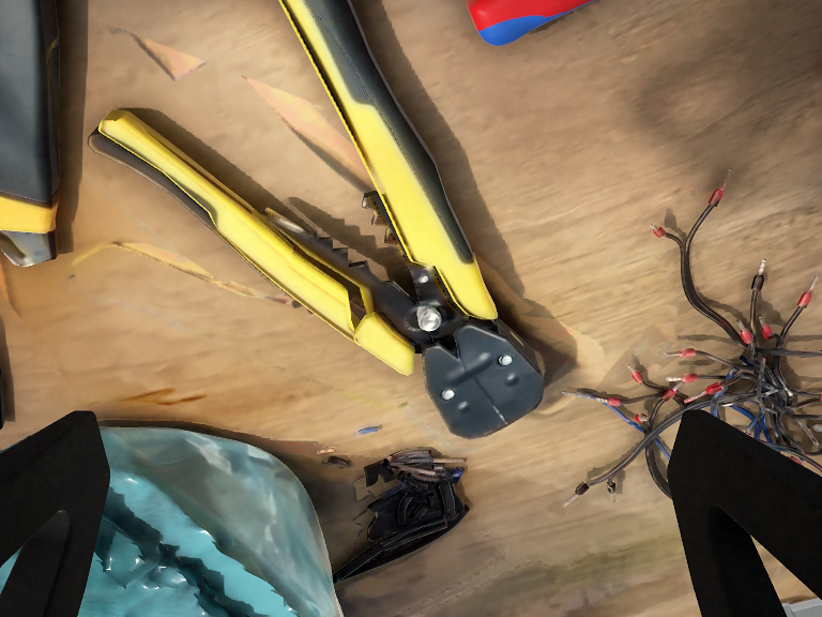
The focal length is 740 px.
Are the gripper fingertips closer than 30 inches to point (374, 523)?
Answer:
yep
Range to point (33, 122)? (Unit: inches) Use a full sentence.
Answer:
Point (33, 122) appears at a camera distance of 9.9 inches.
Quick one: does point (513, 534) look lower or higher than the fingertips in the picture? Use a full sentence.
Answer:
In the picture, point (513, 534) appears lower than the fingertips.
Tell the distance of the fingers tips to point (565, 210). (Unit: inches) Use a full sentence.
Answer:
Measured at the fingertips, my distance to point (565, 210) is 8.1 inches.
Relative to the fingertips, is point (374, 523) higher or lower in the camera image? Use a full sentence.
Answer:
In the camera image, point (374, 523) appears lower than the fingertips.
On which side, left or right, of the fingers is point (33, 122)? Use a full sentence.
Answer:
For alignment with point (33, 122), the direction of travel is left.
